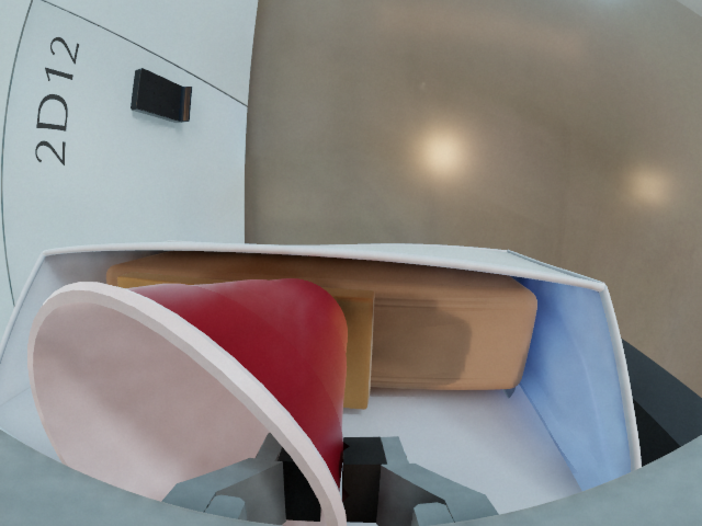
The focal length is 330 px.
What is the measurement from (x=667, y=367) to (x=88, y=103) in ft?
4.56

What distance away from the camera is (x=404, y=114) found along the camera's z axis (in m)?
0.61

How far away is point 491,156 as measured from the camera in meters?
0.61

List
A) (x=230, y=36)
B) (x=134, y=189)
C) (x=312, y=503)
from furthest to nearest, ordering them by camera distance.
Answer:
(x=230, y=36) > (x=134, y=189) > (x=312, y=503)

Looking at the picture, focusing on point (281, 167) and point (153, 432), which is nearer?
point (153, 432)

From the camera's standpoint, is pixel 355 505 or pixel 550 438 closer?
pixel 355 505

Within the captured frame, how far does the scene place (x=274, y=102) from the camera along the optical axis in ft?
2.07

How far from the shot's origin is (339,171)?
2.132 ft

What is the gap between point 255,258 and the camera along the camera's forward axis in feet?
0.87

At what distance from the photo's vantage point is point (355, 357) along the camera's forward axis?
0.18m

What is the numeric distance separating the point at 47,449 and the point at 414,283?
0.815 ft

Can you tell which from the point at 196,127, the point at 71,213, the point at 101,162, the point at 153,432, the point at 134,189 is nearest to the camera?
the point at 153,432

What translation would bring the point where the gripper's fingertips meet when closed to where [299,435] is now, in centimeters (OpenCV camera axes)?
(-0.3, -2.6, -3.3)

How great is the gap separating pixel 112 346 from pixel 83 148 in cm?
27.7

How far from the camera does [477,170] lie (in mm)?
620

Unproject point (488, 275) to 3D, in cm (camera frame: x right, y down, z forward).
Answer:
(10.2, 0.9, 23.1)

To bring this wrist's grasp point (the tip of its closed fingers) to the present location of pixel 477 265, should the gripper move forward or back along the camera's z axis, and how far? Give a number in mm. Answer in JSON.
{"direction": "forward", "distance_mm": 67}

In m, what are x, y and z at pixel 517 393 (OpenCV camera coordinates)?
(0.125, 0.098, 0.214)

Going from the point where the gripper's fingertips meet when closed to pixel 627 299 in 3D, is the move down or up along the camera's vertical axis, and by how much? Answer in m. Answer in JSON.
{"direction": "down", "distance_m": 0.040}

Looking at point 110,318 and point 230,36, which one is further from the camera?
point 230,36

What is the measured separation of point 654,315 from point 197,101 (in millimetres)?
1152

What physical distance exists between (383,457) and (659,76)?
1065 millimetres

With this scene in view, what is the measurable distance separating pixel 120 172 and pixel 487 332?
38.7 cm

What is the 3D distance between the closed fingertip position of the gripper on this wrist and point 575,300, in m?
0.17

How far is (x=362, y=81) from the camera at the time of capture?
60.7 cm

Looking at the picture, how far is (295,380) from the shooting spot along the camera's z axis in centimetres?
6.3

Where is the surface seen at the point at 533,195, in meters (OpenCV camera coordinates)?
(0.385, -0.142, 0.616)
